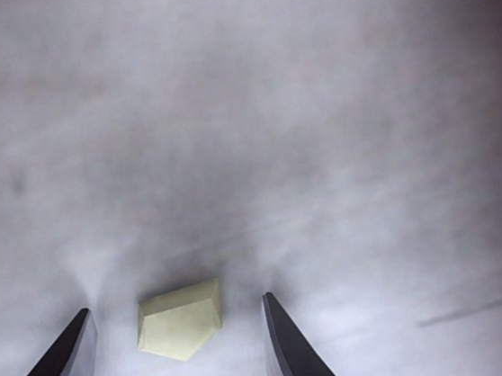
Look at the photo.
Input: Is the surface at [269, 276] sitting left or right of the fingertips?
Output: The lateral correction needed for the surface at [269, 276] is to the right.
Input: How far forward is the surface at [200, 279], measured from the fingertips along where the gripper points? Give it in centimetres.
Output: Moving straight along its axis, the tool tip reaches the level of the surface at [200, 279] after 0.8 cm.
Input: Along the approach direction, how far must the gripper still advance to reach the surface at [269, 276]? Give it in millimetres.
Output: The along-axis distance from the fingertips to the surface at [269, 276] works out to 8 mm.
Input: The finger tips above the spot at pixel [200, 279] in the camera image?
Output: No.
